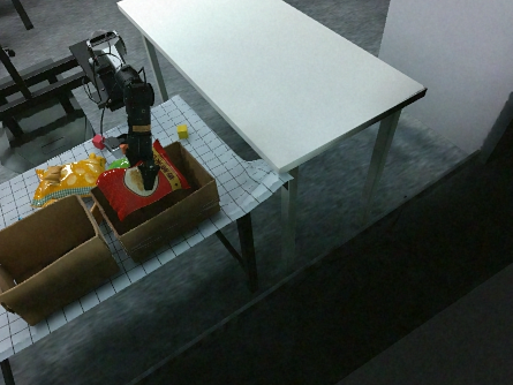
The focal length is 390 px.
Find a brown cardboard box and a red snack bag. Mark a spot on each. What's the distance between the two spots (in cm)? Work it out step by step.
Brown cardboard box: pixel (35, 246), depth ≈ 111.0 cm
Red snack bag: pixel (129, 186), depth ≈ 102.4 cm
Gap in the image plane ≈ 33.1 cm
Depth gap = 111.0 - 102.4 = 8.6 cm
Total distance = √(gap in the image plane² + depth gap²) = √(33.1² + 8.6²) = 34.2 cm
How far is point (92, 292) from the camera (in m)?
1.09
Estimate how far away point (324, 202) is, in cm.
208.0
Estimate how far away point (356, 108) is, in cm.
129.4
